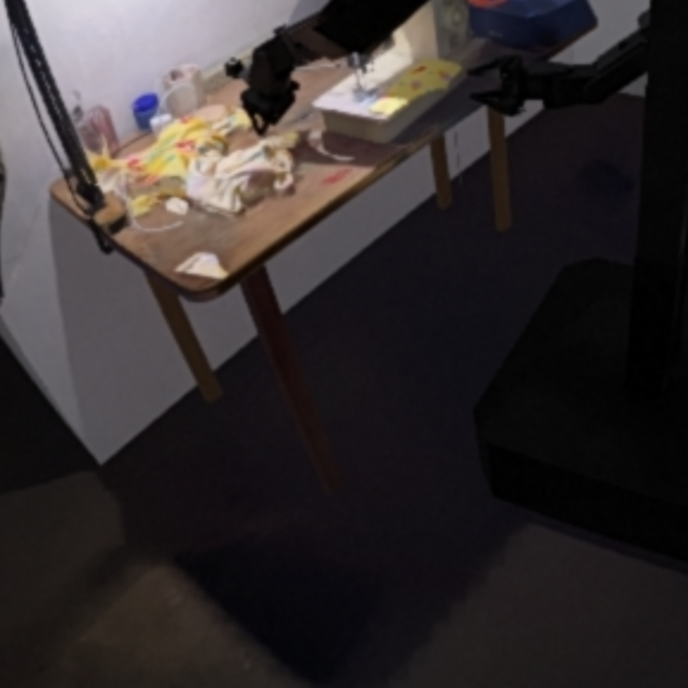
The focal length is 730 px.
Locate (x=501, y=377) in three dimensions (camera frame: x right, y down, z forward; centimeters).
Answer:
(32.6, 7.2, 150.1)

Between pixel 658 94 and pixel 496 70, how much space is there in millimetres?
365

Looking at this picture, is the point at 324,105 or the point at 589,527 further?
the point at 589,527

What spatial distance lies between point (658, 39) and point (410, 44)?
24.65 inches

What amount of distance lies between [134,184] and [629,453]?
106.0 centimetres

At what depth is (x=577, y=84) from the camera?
1.184 m

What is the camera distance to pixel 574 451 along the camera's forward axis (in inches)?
52.42

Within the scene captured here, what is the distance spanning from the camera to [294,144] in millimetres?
1347

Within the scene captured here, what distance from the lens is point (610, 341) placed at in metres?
1.498

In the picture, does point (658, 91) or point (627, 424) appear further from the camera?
point (627, 424)

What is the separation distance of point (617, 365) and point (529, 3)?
85.3 centimetres

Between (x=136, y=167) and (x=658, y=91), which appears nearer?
(x=658, y=91)

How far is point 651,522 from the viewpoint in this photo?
4.198ft

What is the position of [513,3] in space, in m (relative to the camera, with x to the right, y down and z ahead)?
(0.375, -0.786, 1.522)

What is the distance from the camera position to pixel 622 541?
4.542 feet

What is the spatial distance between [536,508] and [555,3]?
1.134m

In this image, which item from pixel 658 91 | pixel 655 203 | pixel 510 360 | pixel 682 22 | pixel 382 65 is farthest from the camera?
pixel 510 360

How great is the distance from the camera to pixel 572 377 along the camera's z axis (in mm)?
1456

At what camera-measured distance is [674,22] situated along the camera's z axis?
842 millimetres

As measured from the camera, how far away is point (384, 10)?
2.849 ft

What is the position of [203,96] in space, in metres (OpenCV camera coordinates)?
(-0.329, -0.538, 1.553)

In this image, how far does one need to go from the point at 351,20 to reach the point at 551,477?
3.008ft

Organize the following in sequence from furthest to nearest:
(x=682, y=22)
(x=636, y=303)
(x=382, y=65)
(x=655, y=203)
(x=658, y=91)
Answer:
(x=382, y=65), (x=636, y=303), (x=655, y=203), (x=658, y=91), (x=682, y=22)
